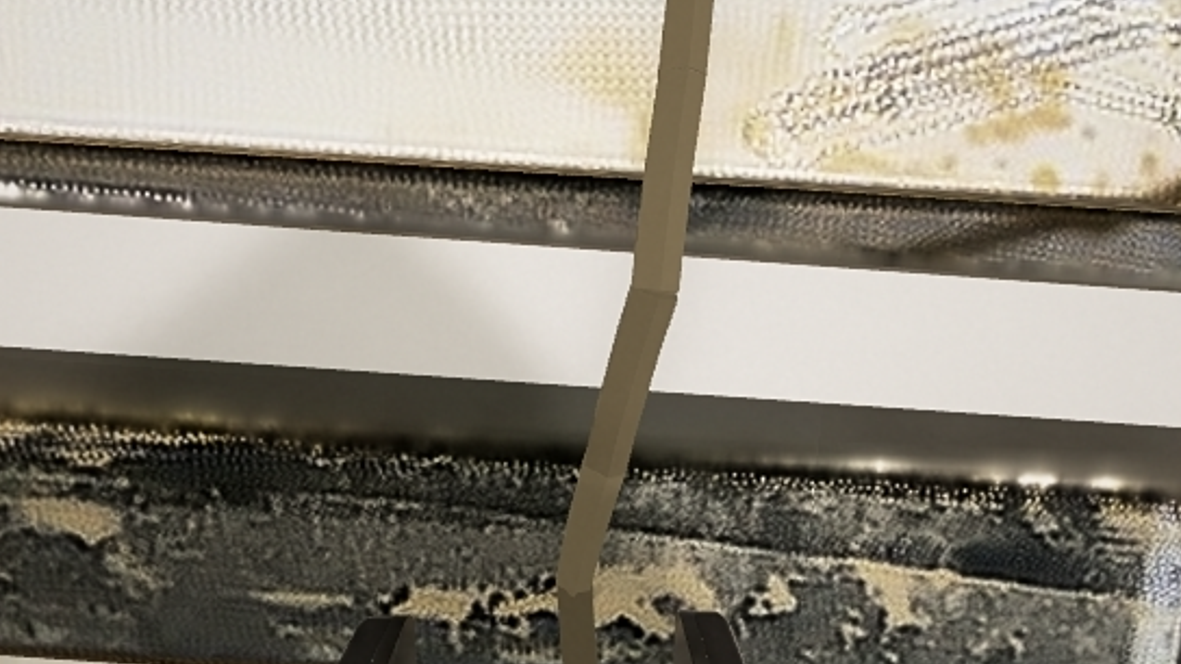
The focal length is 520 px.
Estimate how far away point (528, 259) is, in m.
0.111
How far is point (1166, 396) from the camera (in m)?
0.114
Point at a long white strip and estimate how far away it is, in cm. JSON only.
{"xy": [354, 291], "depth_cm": 11.1}
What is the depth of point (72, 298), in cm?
11.1
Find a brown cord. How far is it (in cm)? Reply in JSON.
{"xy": [632, 341], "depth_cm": 9.4}
